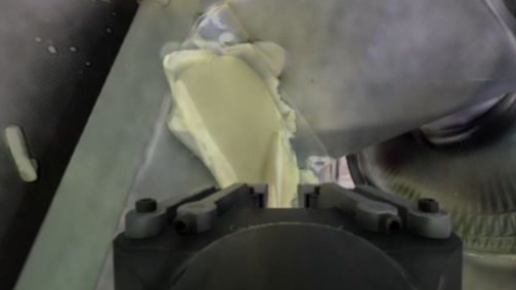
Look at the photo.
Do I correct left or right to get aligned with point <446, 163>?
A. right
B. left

A

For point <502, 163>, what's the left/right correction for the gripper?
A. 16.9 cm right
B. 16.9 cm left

A

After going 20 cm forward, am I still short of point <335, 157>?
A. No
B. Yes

A

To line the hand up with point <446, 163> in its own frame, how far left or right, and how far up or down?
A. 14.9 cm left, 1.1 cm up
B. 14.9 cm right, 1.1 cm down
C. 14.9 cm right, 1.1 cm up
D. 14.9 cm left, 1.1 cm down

C

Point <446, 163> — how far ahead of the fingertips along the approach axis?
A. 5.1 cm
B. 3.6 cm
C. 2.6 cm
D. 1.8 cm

A

